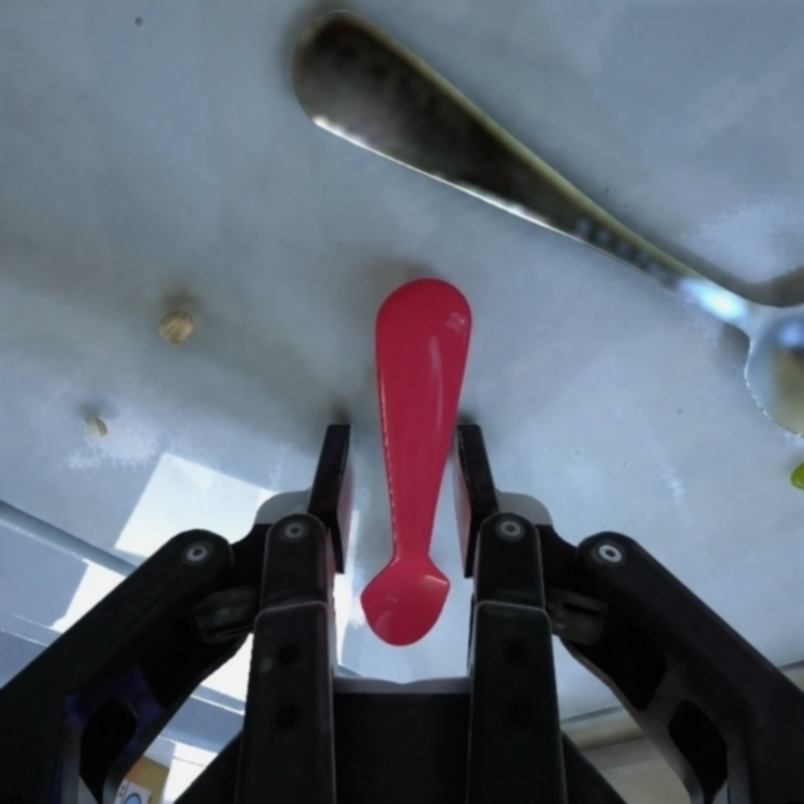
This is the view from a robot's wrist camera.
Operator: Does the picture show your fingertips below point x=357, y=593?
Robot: No.
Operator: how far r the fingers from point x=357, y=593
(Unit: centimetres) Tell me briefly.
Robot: Point x=357, y=593 is located 9.3 centimeters from the end effector's fingertips.
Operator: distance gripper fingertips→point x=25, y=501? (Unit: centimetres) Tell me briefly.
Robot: Straight-line range from the fingertips to point x=25, y=501: 13.5 centimeters.
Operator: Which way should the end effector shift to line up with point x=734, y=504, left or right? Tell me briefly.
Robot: Measured against the claw, point x=734, y=504 lies right.
